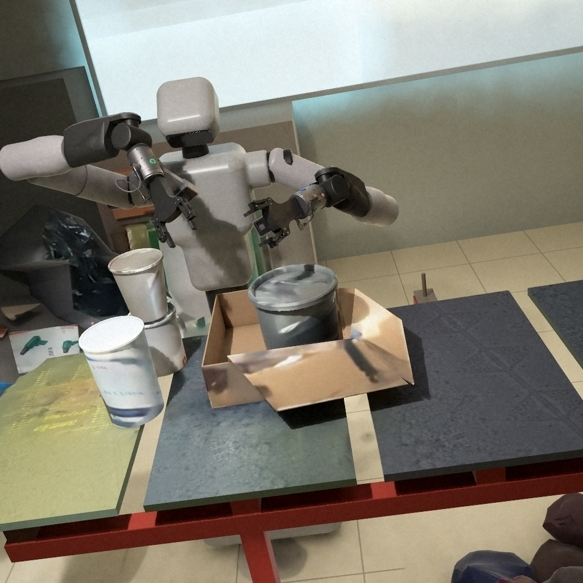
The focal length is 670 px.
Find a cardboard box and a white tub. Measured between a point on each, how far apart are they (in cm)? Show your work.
Cardboard box: pixel (363, 343), depth ≈ 140.4 cm
White tub: pixel (133, 369), depth ≈ 139.2 cm
Offset across the image ≈ 47.9 cm
Depth offset = 140.4 - 139.2 = 1.2 cm
Distance = sqrt(offset across the image^2 + depth offset^2) = sqrt(47.9^2 + 1.2^2) = 47.9 cm
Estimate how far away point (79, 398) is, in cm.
158.7
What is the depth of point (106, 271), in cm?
285.8
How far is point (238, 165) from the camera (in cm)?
176.2
